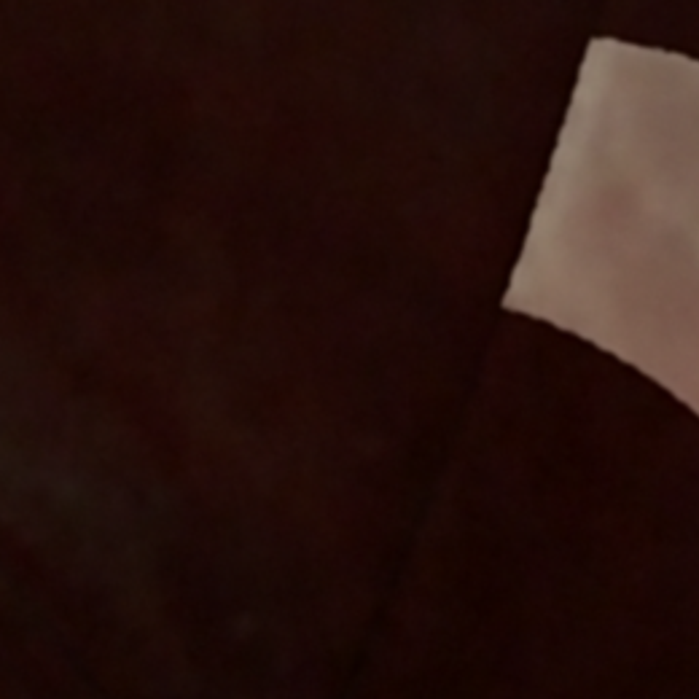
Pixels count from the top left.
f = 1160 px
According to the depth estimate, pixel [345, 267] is 12.1 cm from the camera.
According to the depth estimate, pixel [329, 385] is 12.1 cm from the camera.
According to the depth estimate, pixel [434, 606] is 11.4 cm from the camera.
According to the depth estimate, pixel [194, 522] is 12.0 cm from the camera.
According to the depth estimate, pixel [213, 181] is 12.1 cm from the camera.
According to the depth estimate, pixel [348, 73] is 11.9 cm from the camera.
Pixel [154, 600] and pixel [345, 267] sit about 4.0 cm from each other.
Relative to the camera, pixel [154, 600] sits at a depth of 11.7 cm.
